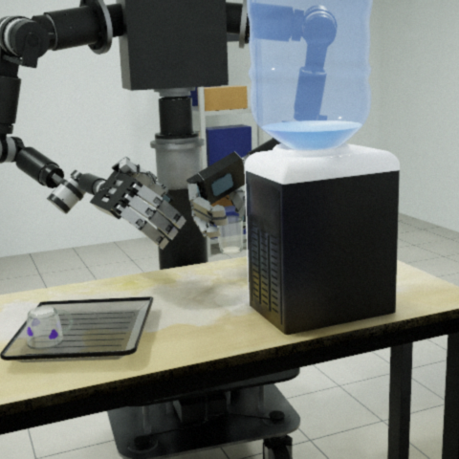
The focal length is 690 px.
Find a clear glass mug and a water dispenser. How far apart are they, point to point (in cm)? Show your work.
Clear glass mug: pixel (39, 320), depth: about 142.0 cm
Water dispenser: pixel (295, 275), depth: about 145.1 cm
Difference in the image plane: about 53.6 cm
Depth difference = 145.1 - 142.0 = 3.1 cm
Distance = sqrt(difference in the image plane^2 + depth difference^2) = sqrt(53.6^2 + 3.1^2) = 53.7 cm
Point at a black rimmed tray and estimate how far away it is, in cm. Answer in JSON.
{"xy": [90, 329], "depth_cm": 152.9}
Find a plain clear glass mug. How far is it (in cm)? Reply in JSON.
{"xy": [227, 246], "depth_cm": 178.7}
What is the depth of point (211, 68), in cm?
199.6
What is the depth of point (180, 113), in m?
2.034
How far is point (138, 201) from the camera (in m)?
1.608
